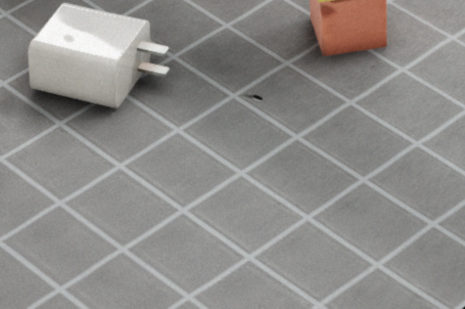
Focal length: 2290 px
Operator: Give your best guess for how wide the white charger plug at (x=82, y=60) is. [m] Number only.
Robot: 0.050
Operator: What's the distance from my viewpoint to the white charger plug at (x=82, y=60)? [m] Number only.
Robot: 1.178
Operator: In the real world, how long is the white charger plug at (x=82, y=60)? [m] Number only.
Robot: 0.074
